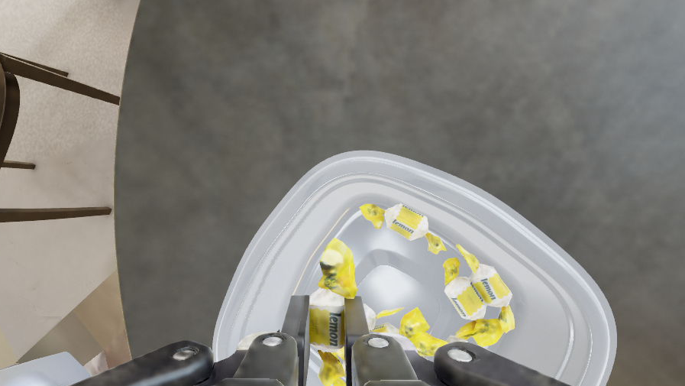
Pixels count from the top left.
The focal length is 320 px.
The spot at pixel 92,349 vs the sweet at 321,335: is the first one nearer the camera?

nope

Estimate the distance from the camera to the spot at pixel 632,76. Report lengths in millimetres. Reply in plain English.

I'd estimate 182 mm.

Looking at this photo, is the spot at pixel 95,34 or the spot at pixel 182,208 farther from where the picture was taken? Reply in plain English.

Probably the spot at pixel 95,34.

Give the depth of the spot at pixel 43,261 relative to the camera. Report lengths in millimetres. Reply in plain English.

1230 mm.

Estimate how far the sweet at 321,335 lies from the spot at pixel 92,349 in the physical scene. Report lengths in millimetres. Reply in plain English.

approx 1543 mm

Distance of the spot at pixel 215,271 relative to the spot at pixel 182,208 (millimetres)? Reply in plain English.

Close to 56 mm.

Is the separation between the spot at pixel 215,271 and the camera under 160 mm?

nope

